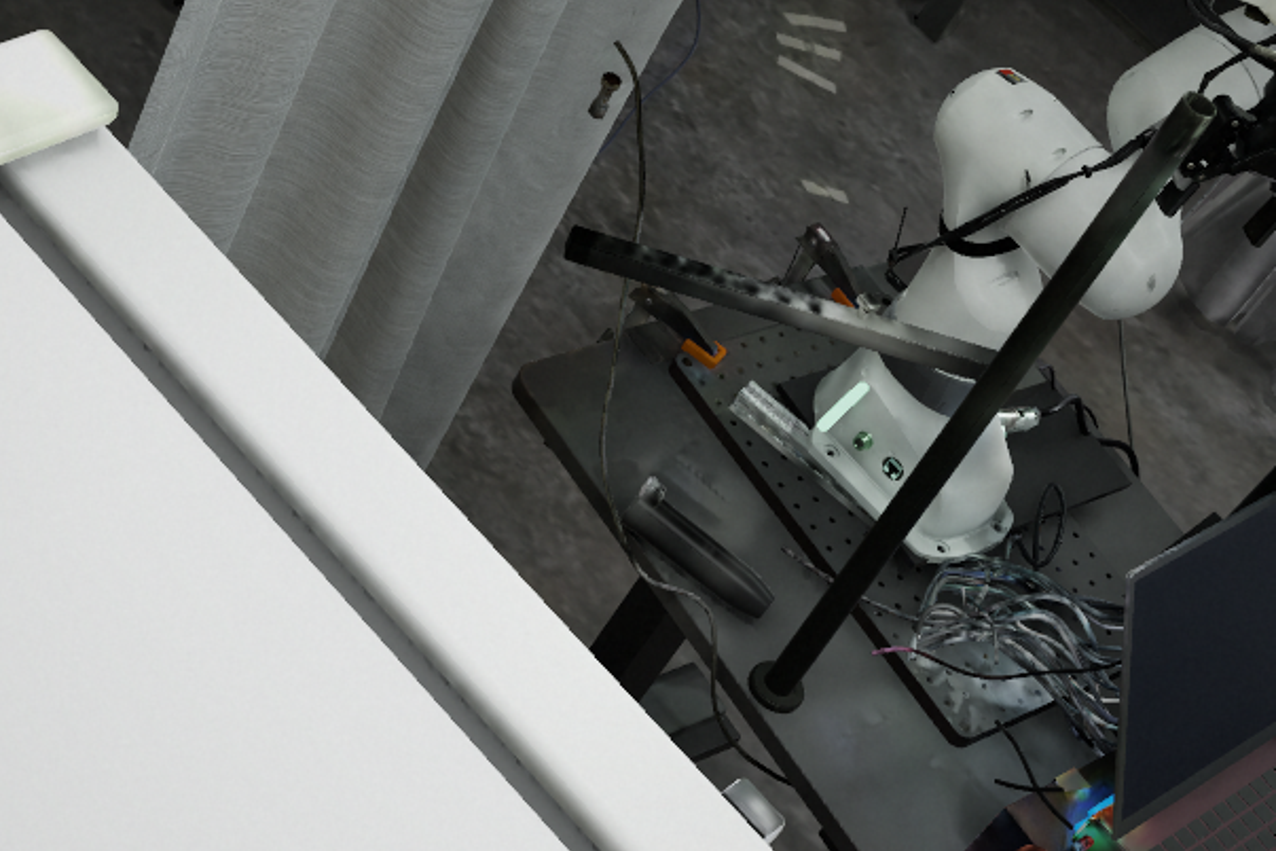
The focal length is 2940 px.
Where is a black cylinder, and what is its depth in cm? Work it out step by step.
Pixel: (693, 551)
Endpoints: (635, 497), (761, 617)
Size in pixels = √((761 - 635)² + (617 - 497)²) = 174 px
Physical size ≈ 15.2 cm
Distance from the camera = focal length × physical size / size in pixels = 2940 × 15.2 / 174 = 256.8 cm
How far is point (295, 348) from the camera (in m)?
1.326
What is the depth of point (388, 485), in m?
1.291
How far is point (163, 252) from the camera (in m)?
1.335
